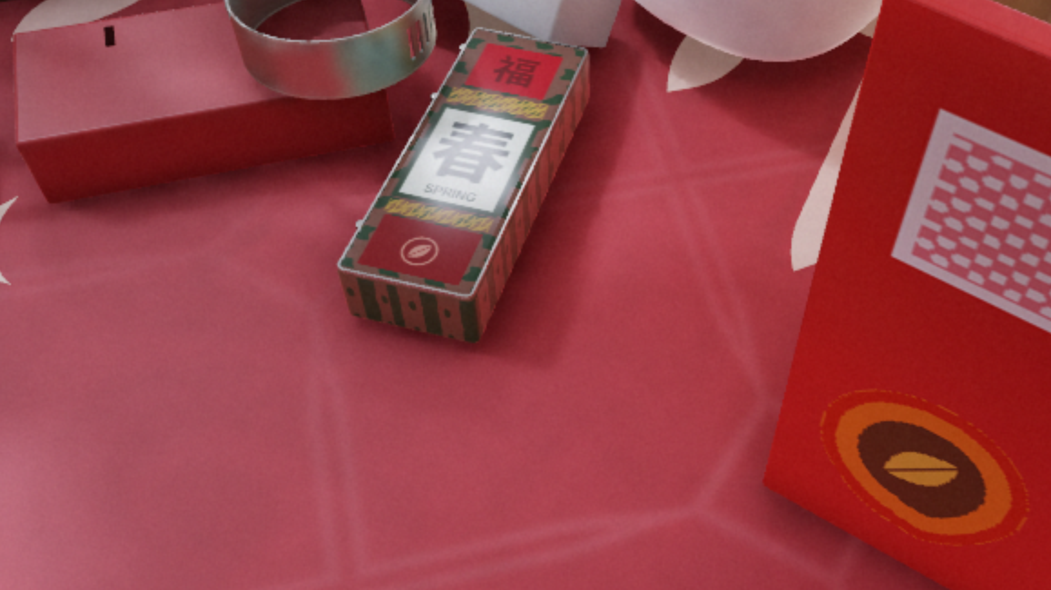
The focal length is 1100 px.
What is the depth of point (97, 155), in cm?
19.5
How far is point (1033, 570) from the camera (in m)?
0.152
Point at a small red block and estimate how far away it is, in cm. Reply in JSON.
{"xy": [162, 118], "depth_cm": 19.4}
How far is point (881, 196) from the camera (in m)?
0.118
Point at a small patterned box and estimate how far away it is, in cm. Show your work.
Pixel: (454, 178)
Opposite edges: (403, 152), (537, 213)
Size in the image = sqrt((537 - 403)^2 + (213 - 152)^2) = 147 px
Physical size: about 2.6 cm
Depth = focal length * physical size / size in the image = 1100 * 2.6 / 147 = 19.5 cm
